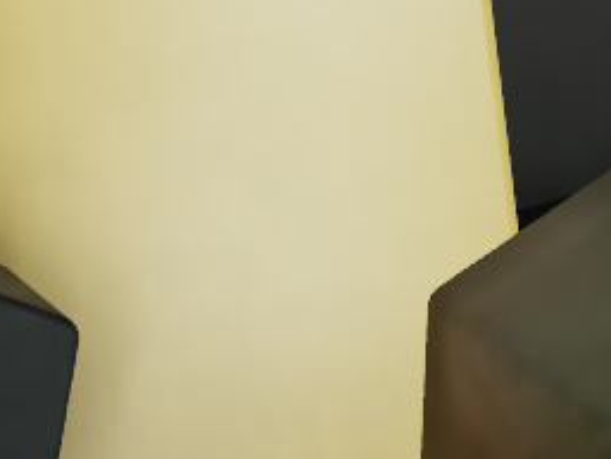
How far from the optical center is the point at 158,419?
0.883ft

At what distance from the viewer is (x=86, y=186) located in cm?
25.5

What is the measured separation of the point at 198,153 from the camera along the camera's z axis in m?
0.260

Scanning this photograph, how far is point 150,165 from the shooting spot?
258mm

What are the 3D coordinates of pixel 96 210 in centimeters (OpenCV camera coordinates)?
(-2.6, -0.2, 25.7)

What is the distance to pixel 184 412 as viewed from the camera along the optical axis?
0.271 meters

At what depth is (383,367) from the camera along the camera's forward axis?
0.282 m

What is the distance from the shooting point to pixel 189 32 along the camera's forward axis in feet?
0.836

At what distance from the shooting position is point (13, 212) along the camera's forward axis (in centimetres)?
25.2

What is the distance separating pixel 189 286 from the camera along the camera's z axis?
0.871ft

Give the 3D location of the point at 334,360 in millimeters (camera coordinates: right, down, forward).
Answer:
(4, 18, 278)
